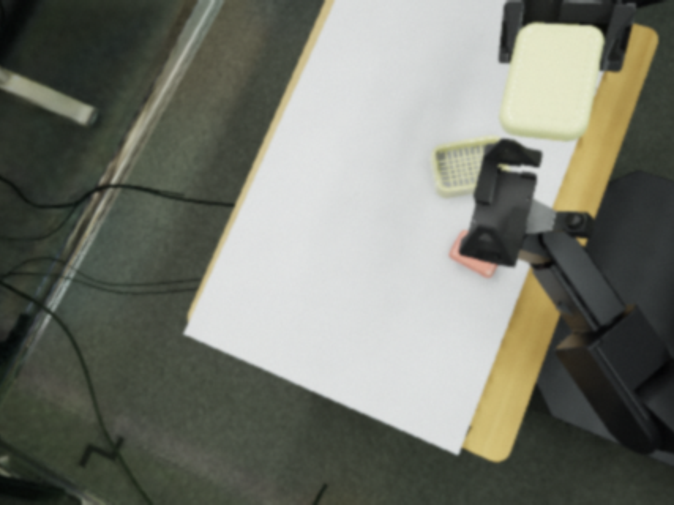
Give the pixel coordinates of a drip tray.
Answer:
(540, 82)

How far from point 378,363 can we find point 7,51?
1777 mm

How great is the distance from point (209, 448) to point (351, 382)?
0.825 meters

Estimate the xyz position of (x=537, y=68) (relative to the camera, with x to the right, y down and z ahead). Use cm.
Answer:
(19.7, -18.0, 56.7)

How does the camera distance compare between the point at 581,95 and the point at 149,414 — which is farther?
the point at 149,414

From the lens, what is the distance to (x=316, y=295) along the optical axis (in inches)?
38.95

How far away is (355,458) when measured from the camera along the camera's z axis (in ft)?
5.089

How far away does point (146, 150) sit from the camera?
181.2 centimetres

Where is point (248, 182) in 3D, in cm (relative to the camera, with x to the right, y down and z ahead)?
(-16.4, -13.0, 106.7)

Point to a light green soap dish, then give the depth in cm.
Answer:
(468,142), 97.5 cm

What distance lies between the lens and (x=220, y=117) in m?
1.801

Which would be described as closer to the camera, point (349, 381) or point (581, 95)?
point (581, 95)

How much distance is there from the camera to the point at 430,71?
1.043m

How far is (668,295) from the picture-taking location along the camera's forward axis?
128.7cm

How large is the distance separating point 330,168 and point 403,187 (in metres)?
0.134

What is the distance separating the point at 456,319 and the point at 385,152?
1.040ft

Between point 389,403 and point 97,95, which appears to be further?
point 97,95

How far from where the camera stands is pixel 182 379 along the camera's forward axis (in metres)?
1.654

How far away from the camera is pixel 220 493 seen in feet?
5.181
